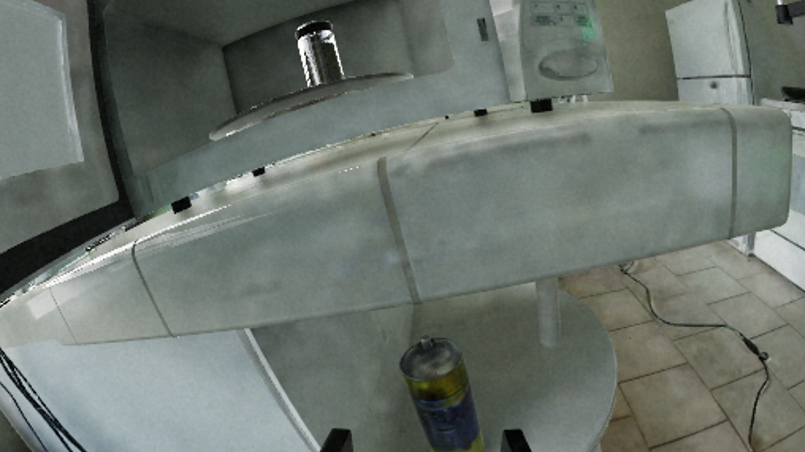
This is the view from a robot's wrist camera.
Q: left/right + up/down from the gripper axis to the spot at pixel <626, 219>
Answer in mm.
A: right 81 and up 88
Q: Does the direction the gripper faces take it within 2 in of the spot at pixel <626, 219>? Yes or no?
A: No.
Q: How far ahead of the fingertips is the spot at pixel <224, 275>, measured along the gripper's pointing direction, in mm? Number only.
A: 31
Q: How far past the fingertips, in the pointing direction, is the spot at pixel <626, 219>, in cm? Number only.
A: 1.2
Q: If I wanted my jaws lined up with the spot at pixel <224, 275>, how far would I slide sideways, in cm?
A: left 9.8
